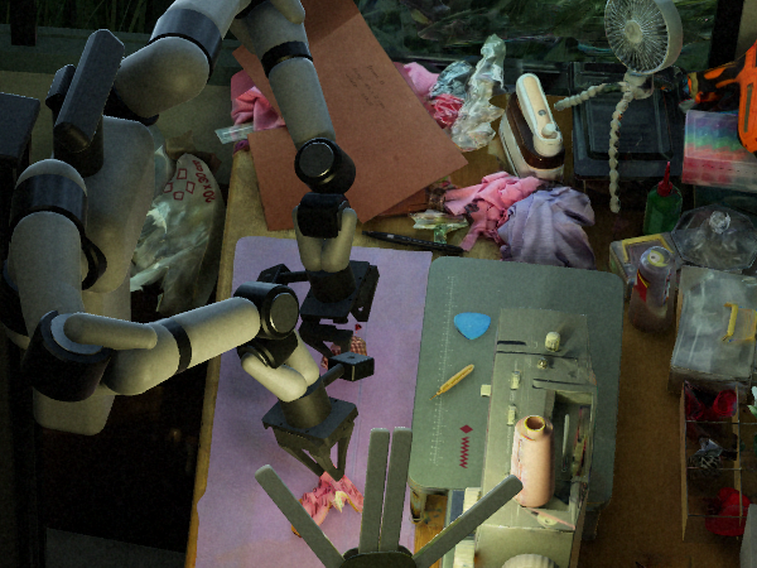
- camera range to the rainbow box at (703, 157): 4.6 metres
- true width of the large clear box at (728, 316): 0.1 metres
